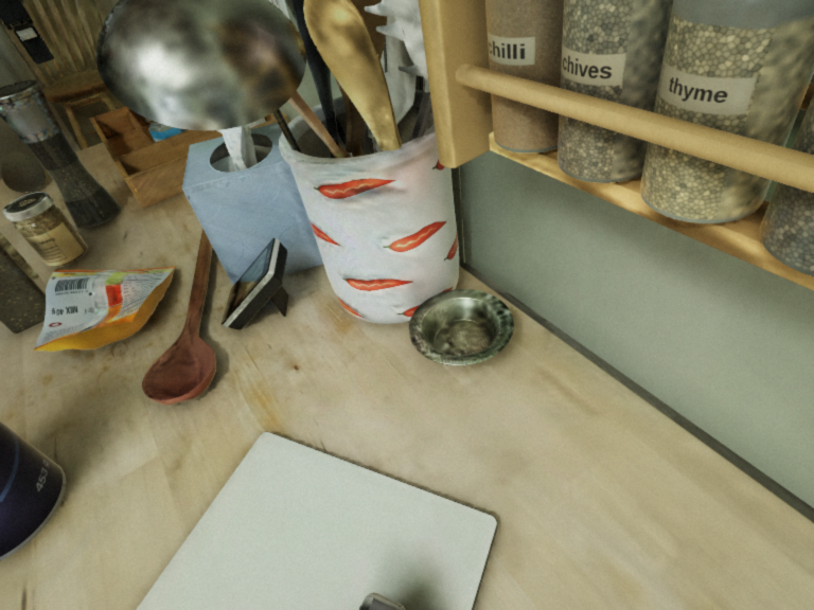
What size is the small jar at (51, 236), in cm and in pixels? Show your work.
True span ≈ 7.2 cm
Edges: (35, 216), (71, 263)
Span in the image = sqrt((71 - 35)^2 + (263 - 216)^2) = 59 px
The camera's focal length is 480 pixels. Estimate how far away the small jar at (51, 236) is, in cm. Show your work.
Depth = focal length * true span / span in the image = 480 * 7.2 / 59 = 58.6 cm
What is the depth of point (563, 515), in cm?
31.5
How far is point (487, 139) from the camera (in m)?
0.287
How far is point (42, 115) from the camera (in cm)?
61.5
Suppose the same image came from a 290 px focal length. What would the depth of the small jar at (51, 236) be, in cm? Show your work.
Depth = focal length * true span / span in the image = 290 * 7.2 / 59 = 35.4 cm
